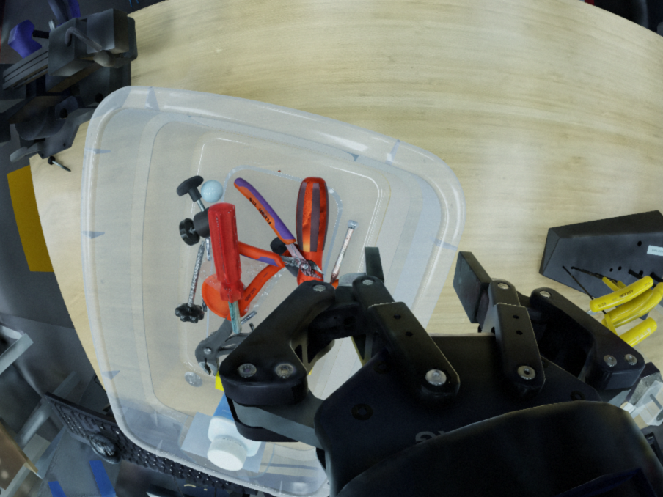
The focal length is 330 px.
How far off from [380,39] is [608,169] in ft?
0.976

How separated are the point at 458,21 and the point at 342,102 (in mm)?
146

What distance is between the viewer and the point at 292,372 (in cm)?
8.0

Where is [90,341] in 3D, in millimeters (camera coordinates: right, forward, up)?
(-423, 449, -158)

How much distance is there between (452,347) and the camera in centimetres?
9.1

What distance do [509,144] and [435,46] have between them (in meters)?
0.123

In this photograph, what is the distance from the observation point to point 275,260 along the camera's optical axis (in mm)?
320

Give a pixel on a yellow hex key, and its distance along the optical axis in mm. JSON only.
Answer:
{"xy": [652, 301], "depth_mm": 202}

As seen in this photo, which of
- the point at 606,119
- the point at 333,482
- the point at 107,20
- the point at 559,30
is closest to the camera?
the point at 333,482

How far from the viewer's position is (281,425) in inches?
3.03

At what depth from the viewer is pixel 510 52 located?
25.5 centimetres

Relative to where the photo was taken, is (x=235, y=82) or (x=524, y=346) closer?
(x=524, y=346)

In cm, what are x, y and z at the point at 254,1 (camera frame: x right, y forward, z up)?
(-8.0, 26.1, 25.1)

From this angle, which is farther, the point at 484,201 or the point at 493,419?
the point at 484,201

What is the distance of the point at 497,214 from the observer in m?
0.316

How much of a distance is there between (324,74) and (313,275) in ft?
0.646

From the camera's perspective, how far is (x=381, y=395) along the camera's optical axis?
0.245ft

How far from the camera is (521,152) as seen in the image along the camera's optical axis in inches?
11.42
